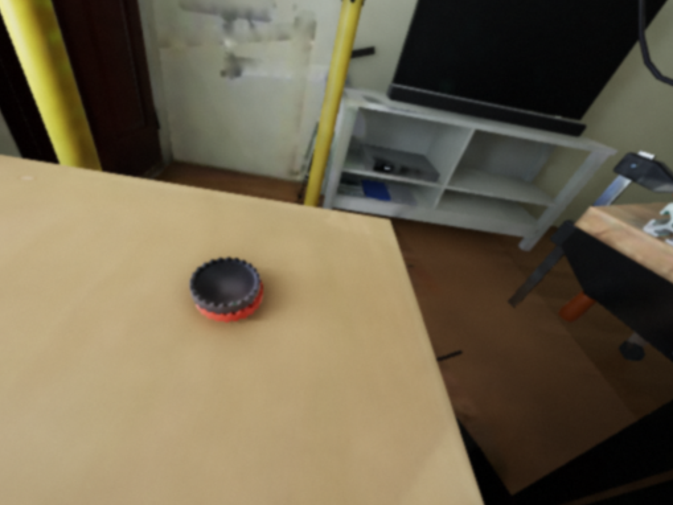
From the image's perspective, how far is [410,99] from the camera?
4.106 feet

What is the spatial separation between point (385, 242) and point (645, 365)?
1.671 metres

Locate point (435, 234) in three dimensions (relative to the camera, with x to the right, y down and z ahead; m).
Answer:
(0.564, -0.114, 1.724)

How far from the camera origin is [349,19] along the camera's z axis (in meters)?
0.837

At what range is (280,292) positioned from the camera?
0.148 metres

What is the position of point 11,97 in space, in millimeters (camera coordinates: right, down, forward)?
(-963, -459, 720)

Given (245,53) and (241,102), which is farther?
(241,102)

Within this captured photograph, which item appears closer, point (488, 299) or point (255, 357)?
point (255, 357)

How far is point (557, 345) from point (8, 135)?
6.662ft

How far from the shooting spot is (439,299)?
129.7 centimetres

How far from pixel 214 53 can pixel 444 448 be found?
6.008 ft

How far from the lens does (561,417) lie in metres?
1.003

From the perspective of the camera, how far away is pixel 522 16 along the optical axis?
46.15 inches

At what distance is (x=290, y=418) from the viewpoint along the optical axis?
10.5cm

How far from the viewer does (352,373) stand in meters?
0.124

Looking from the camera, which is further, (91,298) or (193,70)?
(193,70)

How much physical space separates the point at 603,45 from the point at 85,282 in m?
1.911
